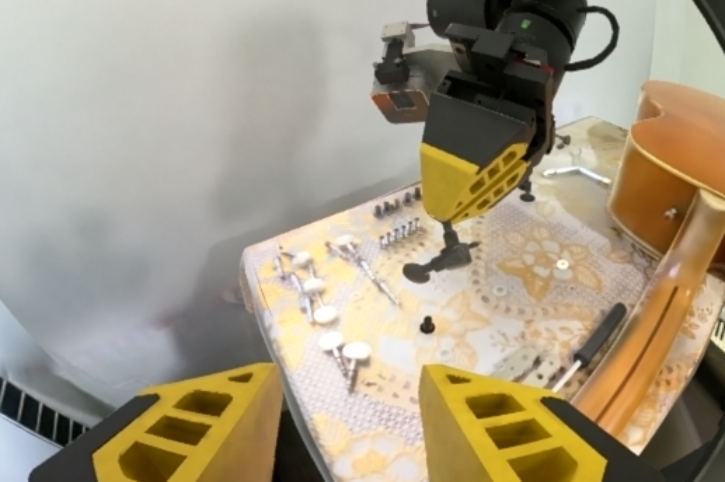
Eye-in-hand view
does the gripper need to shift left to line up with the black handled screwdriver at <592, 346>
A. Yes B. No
B
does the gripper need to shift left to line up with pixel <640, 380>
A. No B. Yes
A
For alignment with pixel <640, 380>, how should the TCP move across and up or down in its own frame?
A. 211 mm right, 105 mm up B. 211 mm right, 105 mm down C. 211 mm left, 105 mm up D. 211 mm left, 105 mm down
B
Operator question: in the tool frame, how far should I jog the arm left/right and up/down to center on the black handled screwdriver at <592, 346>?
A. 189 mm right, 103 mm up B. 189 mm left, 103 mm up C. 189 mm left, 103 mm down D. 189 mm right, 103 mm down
D
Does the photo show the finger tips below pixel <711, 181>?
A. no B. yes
B
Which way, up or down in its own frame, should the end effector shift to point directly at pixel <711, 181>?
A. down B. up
B
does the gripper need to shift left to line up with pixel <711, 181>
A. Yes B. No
B
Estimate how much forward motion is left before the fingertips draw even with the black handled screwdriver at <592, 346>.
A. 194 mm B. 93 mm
B
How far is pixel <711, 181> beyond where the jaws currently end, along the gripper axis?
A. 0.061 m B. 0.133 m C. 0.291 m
B
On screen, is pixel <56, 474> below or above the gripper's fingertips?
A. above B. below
B
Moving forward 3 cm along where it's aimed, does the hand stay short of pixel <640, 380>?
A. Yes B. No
A
